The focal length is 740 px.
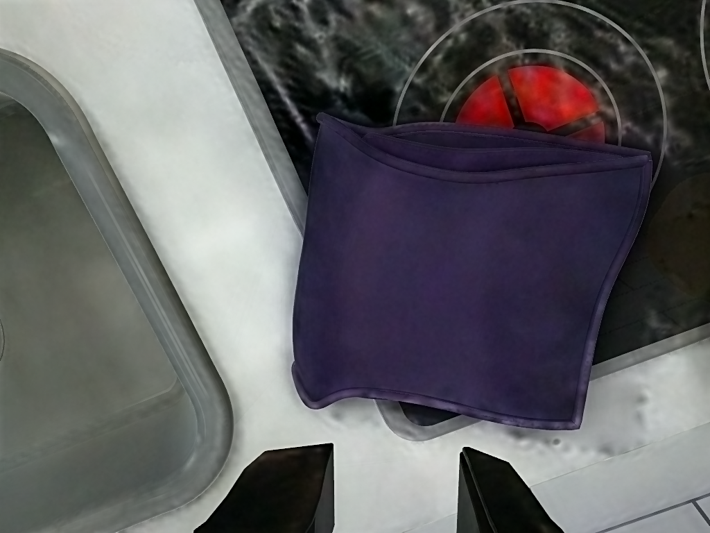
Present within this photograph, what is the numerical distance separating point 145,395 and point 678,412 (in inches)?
8.91

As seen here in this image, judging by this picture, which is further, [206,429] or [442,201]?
[206,429]

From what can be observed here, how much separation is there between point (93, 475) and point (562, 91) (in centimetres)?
23.6

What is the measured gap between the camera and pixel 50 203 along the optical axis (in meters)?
0.314

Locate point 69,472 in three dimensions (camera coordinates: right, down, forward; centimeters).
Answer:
(-12.2, 8.8, 31.9)

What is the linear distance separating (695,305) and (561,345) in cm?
5.4

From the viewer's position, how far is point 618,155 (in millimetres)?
238

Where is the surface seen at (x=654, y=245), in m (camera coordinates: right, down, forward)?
(0.103, -0.007, 0.255)

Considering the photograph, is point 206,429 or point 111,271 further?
point 111,271

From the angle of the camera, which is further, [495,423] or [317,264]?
[495,423]

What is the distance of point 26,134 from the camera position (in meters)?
0.305

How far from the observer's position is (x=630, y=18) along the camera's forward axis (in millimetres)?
233

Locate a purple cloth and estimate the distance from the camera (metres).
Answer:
(456, 225), 0.237 metres

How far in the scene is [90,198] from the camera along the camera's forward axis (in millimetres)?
245

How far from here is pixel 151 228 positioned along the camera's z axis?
25.4 centimetres

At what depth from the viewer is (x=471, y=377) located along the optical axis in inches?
10.04

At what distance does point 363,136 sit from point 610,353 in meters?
0.118

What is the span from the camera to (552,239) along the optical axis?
242 millimetres
